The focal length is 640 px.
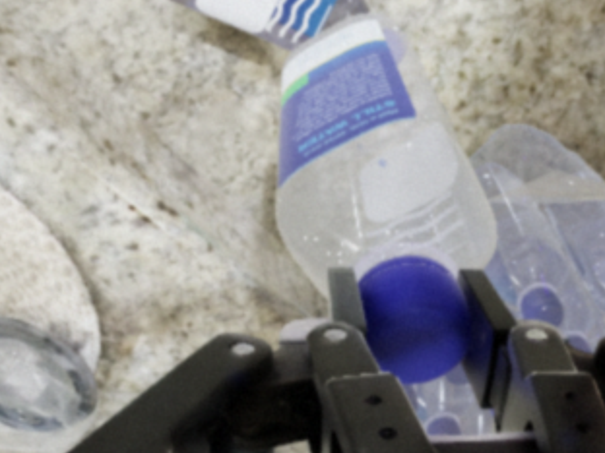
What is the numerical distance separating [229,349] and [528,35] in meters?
0.463

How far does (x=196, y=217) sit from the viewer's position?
20.43 inches

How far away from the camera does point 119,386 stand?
1.828ft

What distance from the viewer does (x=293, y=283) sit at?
1.899 feet

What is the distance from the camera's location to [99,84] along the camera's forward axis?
521mm

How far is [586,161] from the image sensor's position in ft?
1.828

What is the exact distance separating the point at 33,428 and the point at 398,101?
0.521 metres

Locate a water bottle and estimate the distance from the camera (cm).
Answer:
(280, 0), 42.3 cm

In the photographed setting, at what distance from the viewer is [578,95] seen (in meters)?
0.521

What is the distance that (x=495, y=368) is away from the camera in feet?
0.449

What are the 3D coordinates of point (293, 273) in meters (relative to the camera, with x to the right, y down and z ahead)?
(-0.008, 0.044, 0.591)

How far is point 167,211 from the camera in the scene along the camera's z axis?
0.471 meters

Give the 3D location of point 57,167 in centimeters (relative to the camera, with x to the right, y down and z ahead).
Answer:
(-17.5, -4.4, 43.2)
